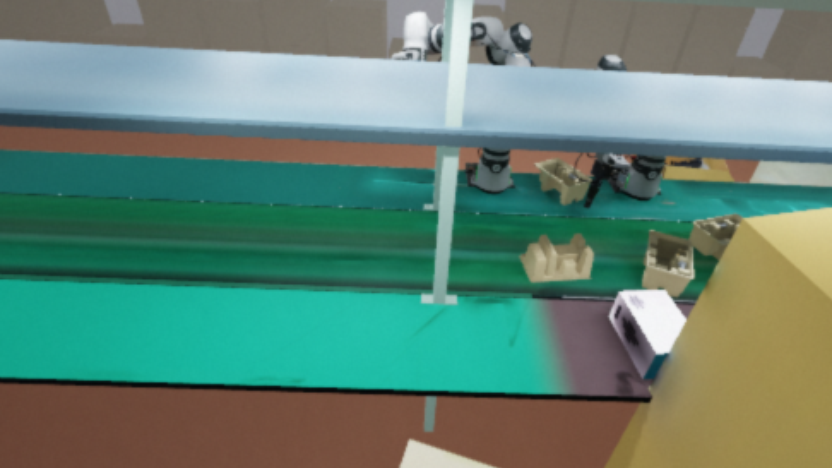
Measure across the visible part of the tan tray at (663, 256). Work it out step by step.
True size: about 15.8 cm
Edge pixels: (643, 259), (693, 269)
Size in the image = sqrt((693 - 643)^2 + (269 - 259)^2) = 51 px
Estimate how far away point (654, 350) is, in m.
1.154
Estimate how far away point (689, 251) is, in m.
1.546
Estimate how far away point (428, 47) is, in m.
1.647
